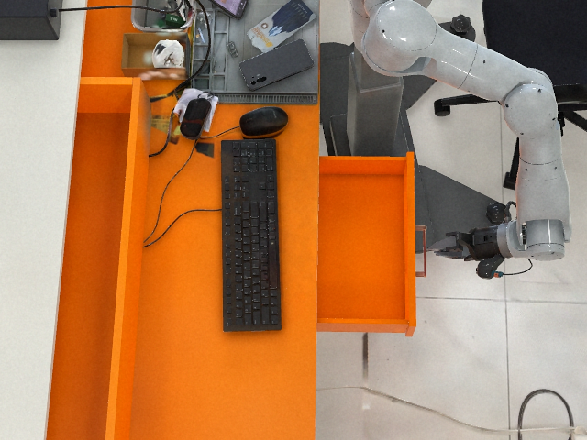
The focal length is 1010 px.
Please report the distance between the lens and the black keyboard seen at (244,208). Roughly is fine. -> 2.3 m
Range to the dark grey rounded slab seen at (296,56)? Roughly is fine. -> 2.4 m
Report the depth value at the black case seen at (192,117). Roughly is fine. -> 2.3 m
